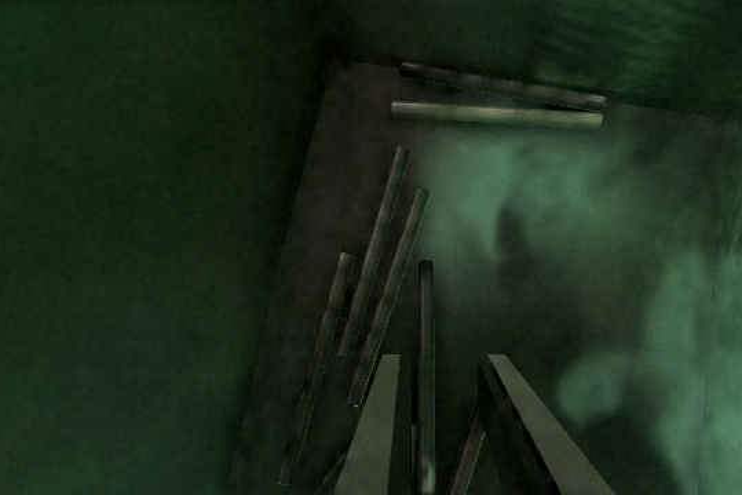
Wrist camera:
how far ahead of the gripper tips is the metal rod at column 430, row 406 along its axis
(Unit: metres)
About 0.041 m

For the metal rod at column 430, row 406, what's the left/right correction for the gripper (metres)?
0.001 m to the left

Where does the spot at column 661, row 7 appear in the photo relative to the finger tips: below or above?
Above

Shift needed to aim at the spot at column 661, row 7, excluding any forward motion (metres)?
0.070 m to the right and 0.104 m up

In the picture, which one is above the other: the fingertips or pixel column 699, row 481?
The fingertips

